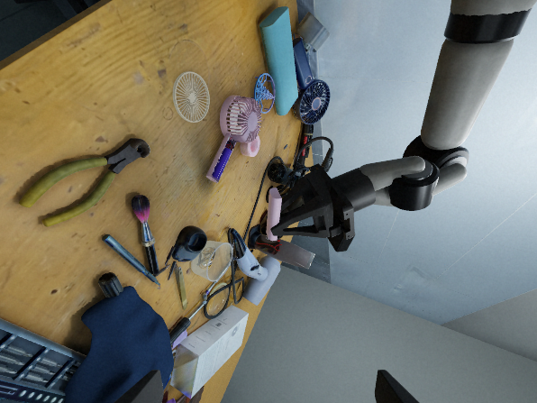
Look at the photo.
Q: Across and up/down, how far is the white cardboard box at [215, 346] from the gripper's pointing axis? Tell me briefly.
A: Go 111 mm left and 280 mm down.
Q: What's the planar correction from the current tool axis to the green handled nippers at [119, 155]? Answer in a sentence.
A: The sideways and vertical offset from the gripper's axis to the green handled nippers at [119, 155] is 154 mm left and 75 mm up.
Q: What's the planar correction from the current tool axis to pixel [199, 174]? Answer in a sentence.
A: The sideways and vertical offset from the gripper's axis to pixel [199, 174] is 114 mm left and 37 mm up.
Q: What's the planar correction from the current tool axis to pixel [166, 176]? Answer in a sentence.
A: The sideways and vertical offset from the gripper's axis to pixel [166, 176] is 139 mm left and 43 mm up.
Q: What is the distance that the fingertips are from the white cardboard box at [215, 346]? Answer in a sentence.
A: Distance from the claw tips to the white cardboard box at [215, 346] is estimated at 414 mm.
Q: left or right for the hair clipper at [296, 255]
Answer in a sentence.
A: The hair clipper at [296, 255] is positioned to the gripper's right.
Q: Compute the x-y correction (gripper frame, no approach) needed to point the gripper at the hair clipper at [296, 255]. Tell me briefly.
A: It's 44 mm right and 157 mm down.
